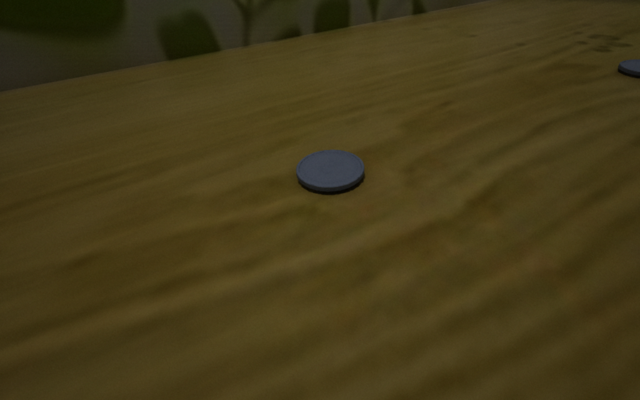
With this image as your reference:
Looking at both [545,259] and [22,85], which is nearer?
[545,259]

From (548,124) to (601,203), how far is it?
43 millimetres

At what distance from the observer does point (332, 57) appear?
0.19m

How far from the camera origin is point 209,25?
0.20 meters

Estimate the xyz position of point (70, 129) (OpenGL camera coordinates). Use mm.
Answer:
(-100, 28, -133)

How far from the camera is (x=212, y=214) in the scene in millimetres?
85

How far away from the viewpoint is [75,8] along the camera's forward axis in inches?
6.44

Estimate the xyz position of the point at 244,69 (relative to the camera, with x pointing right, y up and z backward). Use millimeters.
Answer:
(-41, 71, -181)

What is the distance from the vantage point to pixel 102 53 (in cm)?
18.5

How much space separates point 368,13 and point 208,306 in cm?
25.1

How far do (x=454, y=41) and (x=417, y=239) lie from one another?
17.4cm

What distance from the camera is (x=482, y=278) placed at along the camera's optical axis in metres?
0.07

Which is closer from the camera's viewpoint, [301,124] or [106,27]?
[301,124]

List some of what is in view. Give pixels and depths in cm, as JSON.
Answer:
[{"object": "round grey disc", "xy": [342, 169], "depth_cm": 9.4}]

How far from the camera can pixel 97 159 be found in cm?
11.2

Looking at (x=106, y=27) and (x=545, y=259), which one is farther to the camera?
(x=106, y=27)

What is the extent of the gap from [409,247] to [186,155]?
79 mm

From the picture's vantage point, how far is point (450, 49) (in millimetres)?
188
